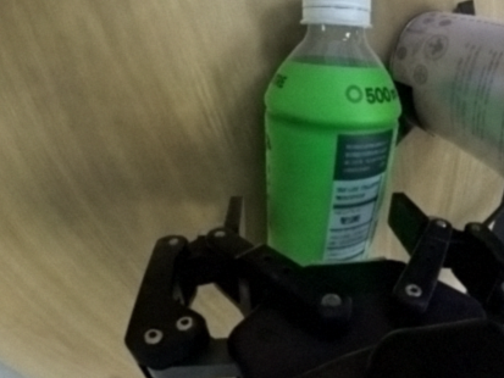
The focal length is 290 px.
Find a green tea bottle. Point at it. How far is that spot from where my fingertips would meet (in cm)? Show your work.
Where the fingertips would meet: at (316, 198), depth ≈ 17.3 cm
Green tea bottle: at (324, 207), depth ≈ 12.5 cm
Forward = object depth - fingertip depth = 12.5 - 17.3 = -4.8 cm
Right of the fingertips ≈ -0.6 cm
Down from the fingertips ≈ 0.2 cm
Straight-line distance = √(forward² + right² + down²) = √((-4.8)² + (-0.6)² + 0.2²) = 4.8 cm
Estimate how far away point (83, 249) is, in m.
0.173
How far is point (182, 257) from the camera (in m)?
0.104
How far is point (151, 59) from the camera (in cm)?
12.8
